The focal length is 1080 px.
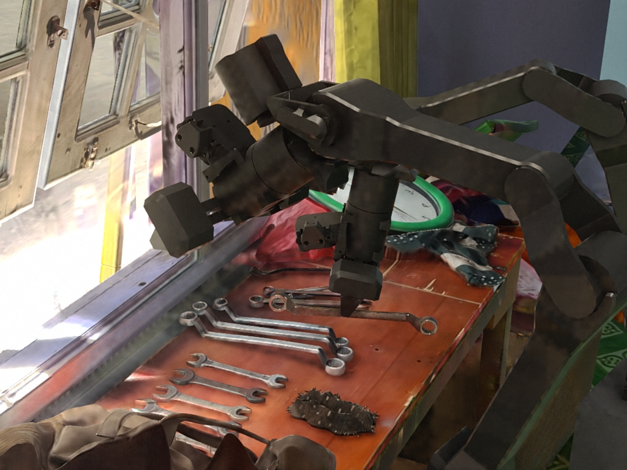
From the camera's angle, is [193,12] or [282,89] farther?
[193,12]

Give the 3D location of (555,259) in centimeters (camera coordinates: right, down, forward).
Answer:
(17.7, 1.8, 79.1)

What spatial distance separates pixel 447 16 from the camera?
2568mm

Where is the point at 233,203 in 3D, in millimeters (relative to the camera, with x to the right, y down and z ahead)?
(-74, -29, 1000)

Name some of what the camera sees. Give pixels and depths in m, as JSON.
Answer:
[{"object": "dark combination wrench", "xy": [272, 291], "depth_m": 1.541}, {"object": "shiny open end wrench", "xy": [275, 385], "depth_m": 1.327}, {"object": "long offset ring wrench", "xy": [325, 338], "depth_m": 1.395}, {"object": "polka dot cloth", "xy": [451, 248], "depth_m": 1.691}]

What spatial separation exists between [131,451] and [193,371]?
0.34 meters

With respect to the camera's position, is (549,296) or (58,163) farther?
(58,163)

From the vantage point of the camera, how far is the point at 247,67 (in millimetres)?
944

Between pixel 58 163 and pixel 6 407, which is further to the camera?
pixel 58 163

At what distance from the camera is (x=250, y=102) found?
947 mm

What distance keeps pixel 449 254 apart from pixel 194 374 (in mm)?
497

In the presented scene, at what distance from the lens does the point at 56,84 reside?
1.55m

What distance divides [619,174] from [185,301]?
653mm

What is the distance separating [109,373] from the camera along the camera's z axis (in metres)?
1.38

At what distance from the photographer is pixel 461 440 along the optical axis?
3.159 ft

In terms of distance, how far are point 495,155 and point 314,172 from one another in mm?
181

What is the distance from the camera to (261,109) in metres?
0.94

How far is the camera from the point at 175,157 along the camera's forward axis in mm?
1452
